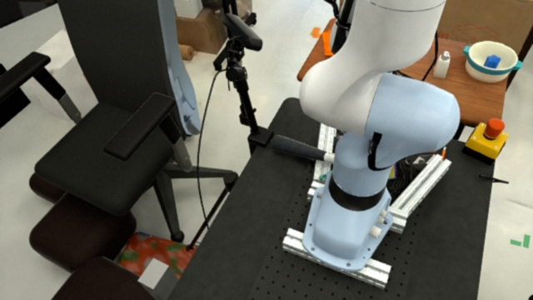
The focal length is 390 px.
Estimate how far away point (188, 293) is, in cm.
86.3
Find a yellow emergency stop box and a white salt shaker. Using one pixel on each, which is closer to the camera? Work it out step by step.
Yellow emergency stop box: pixel (485, 150), depth ≈ 99.1 cm
White salt shaker: pixel (442, 61), depth ≈ 115.7 cm
Compare the depths: 99.1 < 115.7
Closer to the camera: yellow emergency stop box
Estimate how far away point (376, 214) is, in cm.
79.4
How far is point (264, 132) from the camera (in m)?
1.110
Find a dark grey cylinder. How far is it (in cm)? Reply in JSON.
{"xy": [318, 154], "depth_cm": 97.0}
